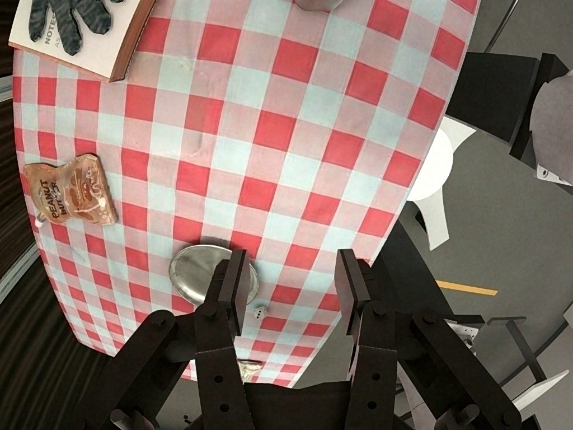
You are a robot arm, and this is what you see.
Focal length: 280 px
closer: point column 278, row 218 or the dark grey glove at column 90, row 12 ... the dark grey glove at column 90, row 12
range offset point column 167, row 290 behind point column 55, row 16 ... 0.253 metres
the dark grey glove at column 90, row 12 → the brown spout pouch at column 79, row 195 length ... 0.239 metres
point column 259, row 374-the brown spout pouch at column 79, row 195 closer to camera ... the brown spout pouch at column 79, row 195
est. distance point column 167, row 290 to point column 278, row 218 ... 0.236 metres
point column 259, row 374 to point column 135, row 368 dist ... 0.596 metres
